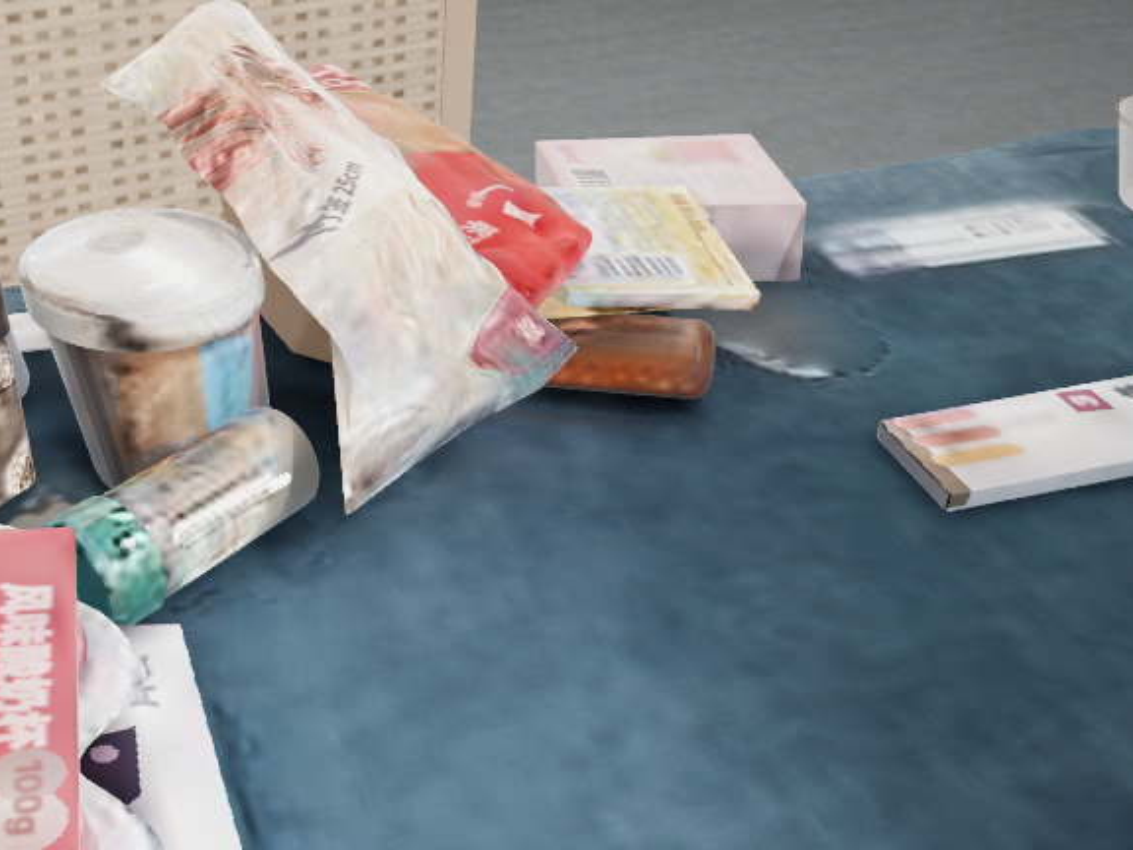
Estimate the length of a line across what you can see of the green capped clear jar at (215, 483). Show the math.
Real size: about 3.7 cm
Endpoints: (190, 442), (250, 540)
Size in pixels = sqrt((250 - 190)^2 + (540 - 442)^2) = 115 px
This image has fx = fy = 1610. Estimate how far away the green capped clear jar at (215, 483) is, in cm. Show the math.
Depth = focal length * real size / size in pixels = 1610 * 3.7 / 115 = 51.8 cm
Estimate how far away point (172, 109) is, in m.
0.608
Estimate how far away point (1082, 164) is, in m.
0.803
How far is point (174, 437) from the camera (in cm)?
53.1
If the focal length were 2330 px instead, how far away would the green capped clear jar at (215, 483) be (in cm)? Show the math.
Depth = focal length * real size / size in pixels = 2330 * 3.7 / 115 = 75.0 cm
